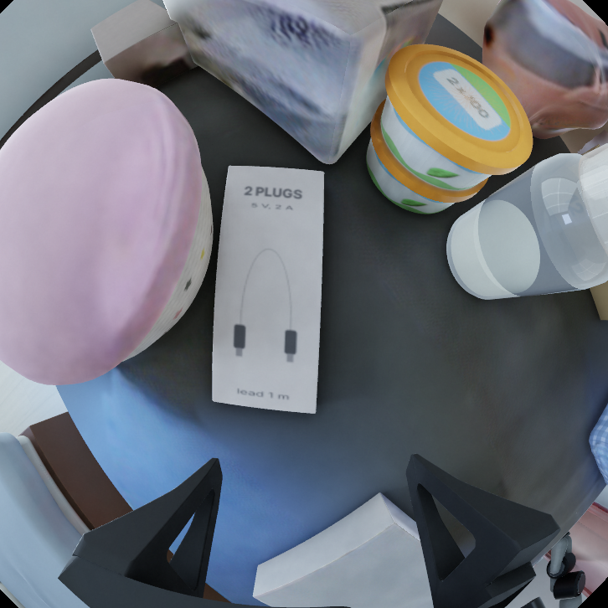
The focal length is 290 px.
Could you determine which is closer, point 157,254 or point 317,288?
point 157,254

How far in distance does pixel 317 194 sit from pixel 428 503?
202 millimetres

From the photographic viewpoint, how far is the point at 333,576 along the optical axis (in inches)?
6.31

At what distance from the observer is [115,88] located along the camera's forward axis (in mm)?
104

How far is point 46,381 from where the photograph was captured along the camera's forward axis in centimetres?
11.0

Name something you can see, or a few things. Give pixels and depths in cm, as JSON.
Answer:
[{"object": "beige box", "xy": [131, 33], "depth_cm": 15.8}, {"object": "round pink-topped container", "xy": [121, 251], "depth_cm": 10.2}, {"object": "clear plastic container", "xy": [537, 213], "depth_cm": 10.9}, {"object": "flat white cardboard box", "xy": [252, 367], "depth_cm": 19.2}]

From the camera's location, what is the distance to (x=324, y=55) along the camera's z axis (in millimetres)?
108

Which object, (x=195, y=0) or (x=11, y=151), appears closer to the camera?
(x=11, y=151)

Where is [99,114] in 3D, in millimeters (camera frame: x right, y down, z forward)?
(-102, -95, 94)

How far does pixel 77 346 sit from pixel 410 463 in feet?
0.540

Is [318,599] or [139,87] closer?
[139,87]

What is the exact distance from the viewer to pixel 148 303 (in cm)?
11.8

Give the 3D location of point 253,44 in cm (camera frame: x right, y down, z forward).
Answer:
(-3.3, -17.6, 13.5)

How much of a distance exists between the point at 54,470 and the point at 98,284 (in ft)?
3.684

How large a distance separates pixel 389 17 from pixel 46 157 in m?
0.189

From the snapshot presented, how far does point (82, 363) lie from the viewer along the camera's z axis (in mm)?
109

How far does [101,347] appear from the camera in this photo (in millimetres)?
110

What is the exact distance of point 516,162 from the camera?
120 mm
